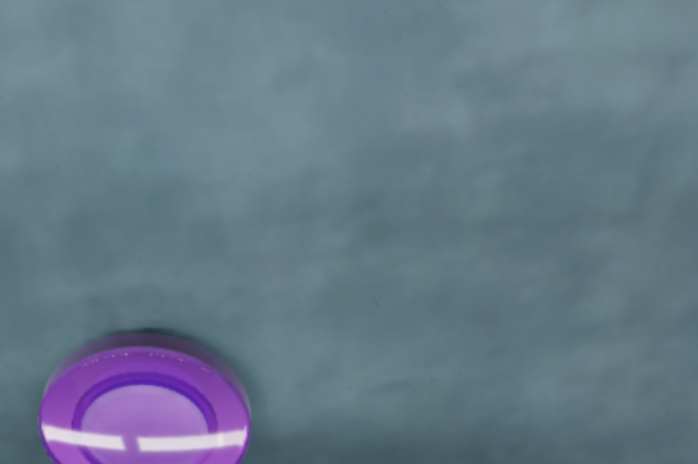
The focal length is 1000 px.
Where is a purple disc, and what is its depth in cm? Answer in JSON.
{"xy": [108, 437], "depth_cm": 14.2}
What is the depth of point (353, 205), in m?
0.128
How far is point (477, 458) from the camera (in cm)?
15.6
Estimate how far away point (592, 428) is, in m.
0.153
